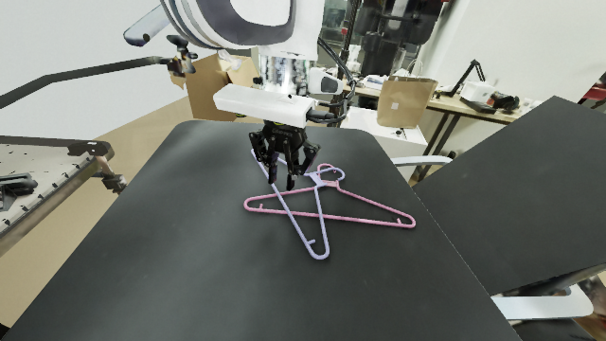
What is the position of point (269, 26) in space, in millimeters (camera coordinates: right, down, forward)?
(-37, -158, 233)

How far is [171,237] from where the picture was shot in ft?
1.28

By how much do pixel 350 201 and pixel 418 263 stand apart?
0.18 metres

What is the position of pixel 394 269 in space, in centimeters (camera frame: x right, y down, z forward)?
(16.7, 18.1, 38.8)

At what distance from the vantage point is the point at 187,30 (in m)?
0.27

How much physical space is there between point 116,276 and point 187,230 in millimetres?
113

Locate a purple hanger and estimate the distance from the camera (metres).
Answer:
[306, 242], 0.395 metres

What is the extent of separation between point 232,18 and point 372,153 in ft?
1.92

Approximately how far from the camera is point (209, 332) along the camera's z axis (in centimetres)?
28.6

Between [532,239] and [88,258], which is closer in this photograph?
[88,258]

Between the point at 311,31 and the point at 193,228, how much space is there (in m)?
0.39

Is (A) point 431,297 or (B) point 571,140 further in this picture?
(B) point 571,140

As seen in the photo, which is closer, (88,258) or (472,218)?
(88,258)

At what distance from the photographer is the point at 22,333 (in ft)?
0.87

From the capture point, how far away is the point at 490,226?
24.24 inches

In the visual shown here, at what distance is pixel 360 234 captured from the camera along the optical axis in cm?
44.1

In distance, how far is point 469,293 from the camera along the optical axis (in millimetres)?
369

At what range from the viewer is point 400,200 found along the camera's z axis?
1.765ft

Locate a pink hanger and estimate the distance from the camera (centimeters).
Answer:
(337, 183), 55.1 centimeters
